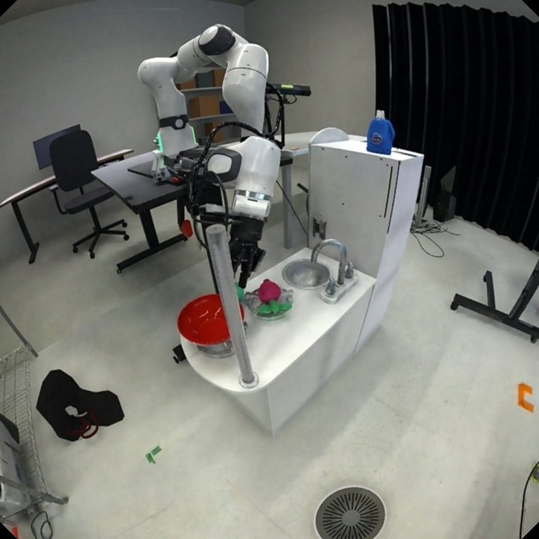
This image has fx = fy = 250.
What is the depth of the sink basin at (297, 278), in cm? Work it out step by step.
Real span ≈ 16.5 cm
Edge pixels: (282, 274), (333, 274)
Apparent span = 333 − 282 = 51 px
Depth = focal length × real span ÷ apparent span = 250 × 16.5 ÷ 51 = 80.9 cm
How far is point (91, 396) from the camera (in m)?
0.851
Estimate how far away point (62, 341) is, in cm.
110.7
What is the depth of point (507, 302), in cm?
113.8
